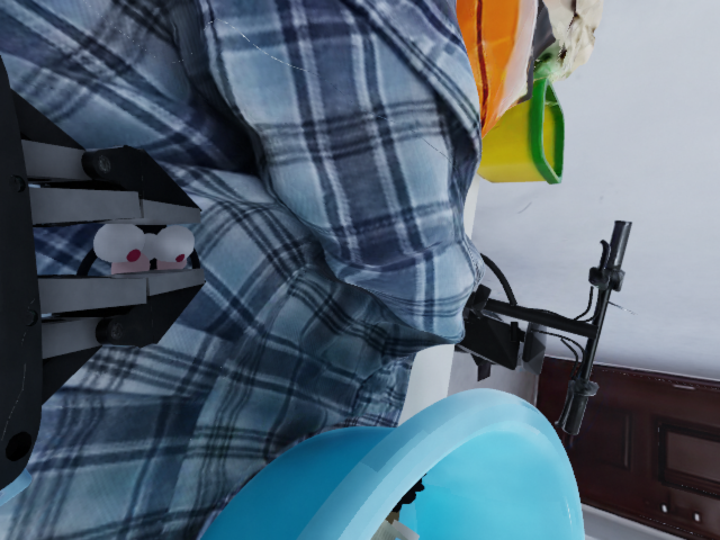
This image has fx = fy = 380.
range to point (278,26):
0.135m.
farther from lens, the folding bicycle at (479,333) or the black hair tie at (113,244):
The folding bicycle.
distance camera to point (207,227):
0.201m.
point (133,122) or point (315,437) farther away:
Point (315,437).
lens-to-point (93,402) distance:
0.162m.
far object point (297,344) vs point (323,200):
Point (297,344).
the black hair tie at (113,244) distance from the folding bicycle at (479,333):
1.337m.
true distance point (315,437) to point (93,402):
0.124m.
